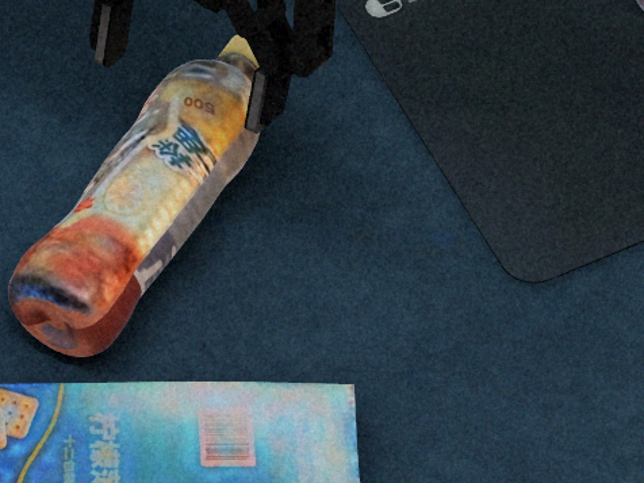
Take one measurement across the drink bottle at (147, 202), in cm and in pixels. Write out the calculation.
Real span ≈ 6.0 cm
Endpoints: (100, 167), (190, 234)
Span in the image = √((190 − 100)² + (234 − 167)²) = 112 px
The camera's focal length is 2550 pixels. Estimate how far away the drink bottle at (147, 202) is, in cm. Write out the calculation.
Distance from the camera = focal length × real span ÷ span in the image = 2550 × 6.0 ÷ 112 = 136.6 cm
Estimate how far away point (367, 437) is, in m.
1.370
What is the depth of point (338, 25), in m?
1.525
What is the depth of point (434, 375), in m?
1.395
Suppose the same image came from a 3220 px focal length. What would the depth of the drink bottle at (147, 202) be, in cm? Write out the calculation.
Distance from the camera = focal length × real span ÷ span in the image = 3220 × 6.0 ÷ 112 = 172.5 cm
